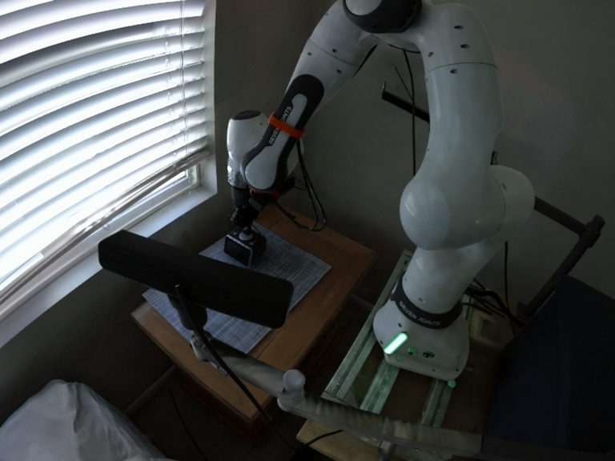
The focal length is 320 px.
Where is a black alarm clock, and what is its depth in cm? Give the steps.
Pixel: (244, 250)
Edge pixels: (227, 234), (260, 254)
Span in pixels = √((260 - 227)² + (254 - 234)²) = 39 px
Real span ≈ 11.4 cm
Distance from the camera = focal length · real span / span in pixels = 320 · 11.4 / 39 = 93.5 cm
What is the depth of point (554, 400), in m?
0.330
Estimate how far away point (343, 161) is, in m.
1.235
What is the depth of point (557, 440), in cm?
26.2
